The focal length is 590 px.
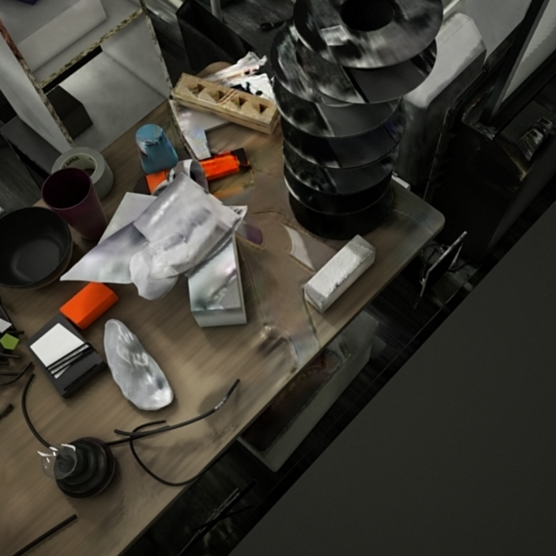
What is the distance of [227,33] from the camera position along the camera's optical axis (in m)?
2.12

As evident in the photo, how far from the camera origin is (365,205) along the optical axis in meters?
1.06

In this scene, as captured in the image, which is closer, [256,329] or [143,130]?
[256,329]

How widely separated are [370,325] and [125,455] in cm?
71.9

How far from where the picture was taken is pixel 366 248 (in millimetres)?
1046

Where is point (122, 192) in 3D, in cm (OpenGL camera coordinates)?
(-31.4, 17.3, -120.8)

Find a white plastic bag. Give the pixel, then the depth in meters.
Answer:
(158, 238), 1.043 meters

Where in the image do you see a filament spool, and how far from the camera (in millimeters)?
[357,39], 778 millimeters

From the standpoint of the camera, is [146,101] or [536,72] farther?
[146,101]

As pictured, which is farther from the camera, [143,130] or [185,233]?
[143,130]

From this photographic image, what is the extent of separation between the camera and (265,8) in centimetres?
243.5

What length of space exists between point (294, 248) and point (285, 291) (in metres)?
0.09

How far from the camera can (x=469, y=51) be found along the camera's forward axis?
1705 mm

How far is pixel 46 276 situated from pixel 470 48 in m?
1.33

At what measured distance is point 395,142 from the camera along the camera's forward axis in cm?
95.1

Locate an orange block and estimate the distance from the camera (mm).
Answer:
(89, 296), 1074 mm

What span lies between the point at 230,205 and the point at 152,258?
0.724ft

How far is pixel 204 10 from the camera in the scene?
207.6cm

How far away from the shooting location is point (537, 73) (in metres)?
1.01

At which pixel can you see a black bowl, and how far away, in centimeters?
[40,256], 115.2 centimeters

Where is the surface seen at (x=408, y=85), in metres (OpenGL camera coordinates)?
(0.180, 0.265, -0.820)

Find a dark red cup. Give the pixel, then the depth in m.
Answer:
(71, 193), 1.121 m
